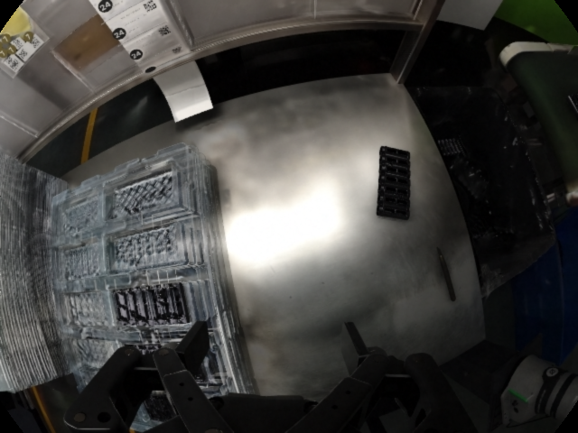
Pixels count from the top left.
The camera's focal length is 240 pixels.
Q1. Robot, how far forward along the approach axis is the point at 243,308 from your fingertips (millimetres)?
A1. 262

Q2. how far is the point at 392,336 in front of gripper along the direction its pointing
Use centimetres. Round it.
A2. 23

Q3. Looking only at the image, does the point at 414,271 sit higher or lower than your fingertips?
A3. Higher.

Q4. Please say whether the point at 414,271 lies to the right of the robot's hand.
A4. Yes.

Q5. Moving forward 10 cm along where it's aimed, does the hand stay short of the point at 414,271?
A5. Yes.

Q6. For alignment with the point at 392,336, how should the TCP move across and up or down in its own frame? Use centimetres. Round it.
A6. 21 right / 18 down

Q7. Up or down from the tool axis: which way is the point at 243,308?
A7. down

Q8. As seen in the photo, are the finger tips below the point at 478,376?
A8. No.

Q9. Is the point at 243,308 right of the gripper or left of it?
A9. left

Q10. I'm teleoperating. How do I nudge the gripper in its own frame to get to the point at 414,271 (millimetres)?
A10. 257 right / 51 down / 264 forward

